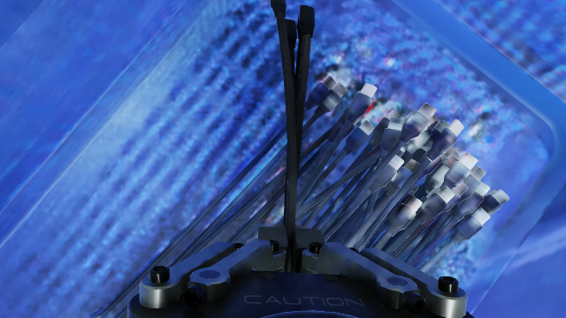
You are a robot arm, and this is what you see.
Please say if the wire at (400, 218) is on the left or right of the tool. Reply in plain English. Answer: With respect to the fingers, the wire at (400, 218) is located on the right.
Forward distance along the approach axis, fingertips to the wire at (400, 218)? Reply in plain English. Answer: The fingertips would draw level with the wire at (400, 218) after a forward move of 22 millimetres.
